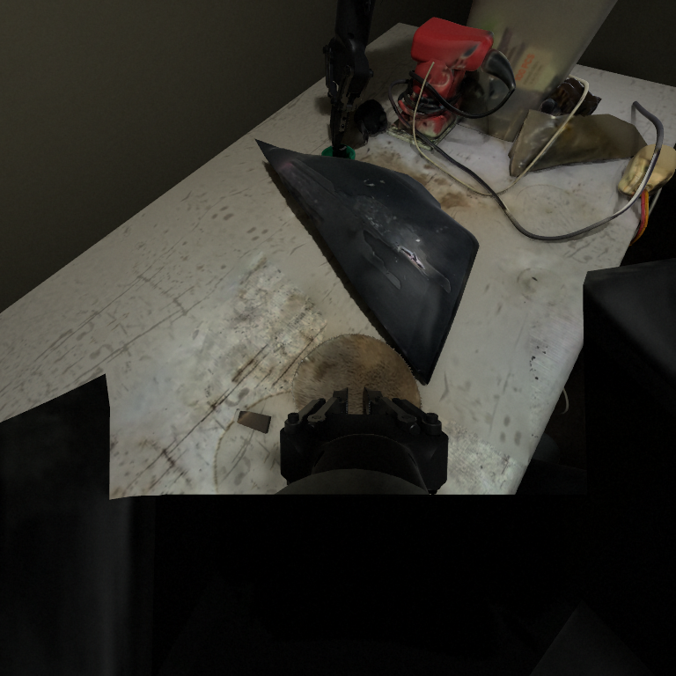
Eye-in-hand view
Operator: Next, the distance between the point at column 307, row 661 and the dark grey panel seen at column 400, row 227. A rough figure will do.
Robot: Around 32 centimeters.
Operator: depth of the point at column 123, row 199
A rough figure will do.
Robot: Somewhere near 50 centimeters.
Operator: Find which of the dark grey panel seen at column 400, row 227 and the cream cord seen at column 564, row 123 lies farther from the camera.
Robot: the cream cord
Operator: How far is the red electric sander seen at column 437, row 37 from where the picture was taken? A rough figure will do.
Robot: It's about 35 centimeters away.
